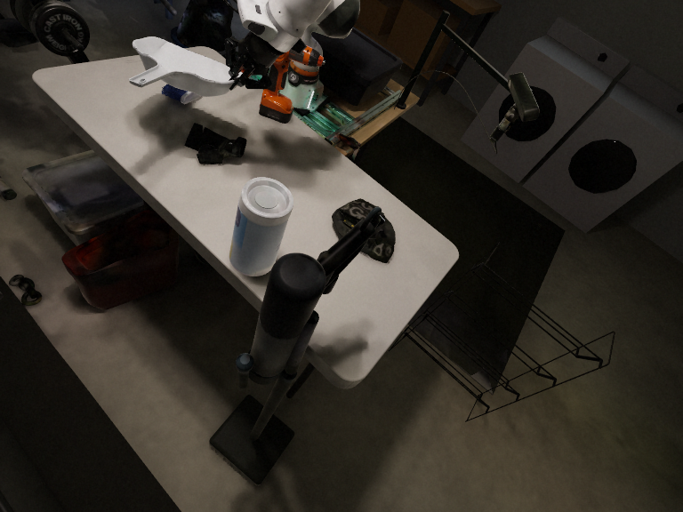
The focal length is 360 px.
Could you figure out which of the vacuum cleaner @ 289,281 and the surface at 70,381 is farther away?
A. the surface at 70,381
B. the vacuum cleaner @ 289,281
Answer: A
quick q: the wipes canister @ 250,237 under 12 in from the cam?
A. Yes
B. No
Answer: B
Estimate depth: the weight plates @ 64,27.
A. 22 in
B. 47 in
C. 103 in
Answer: B
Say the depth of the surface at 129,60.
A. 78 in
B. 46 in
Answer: B
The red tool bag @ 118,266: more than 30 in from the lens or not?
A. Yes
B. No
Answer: A
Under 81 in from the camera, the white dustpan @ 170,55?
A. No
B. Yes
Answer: B
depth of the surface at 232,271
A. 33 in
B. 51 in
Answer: A
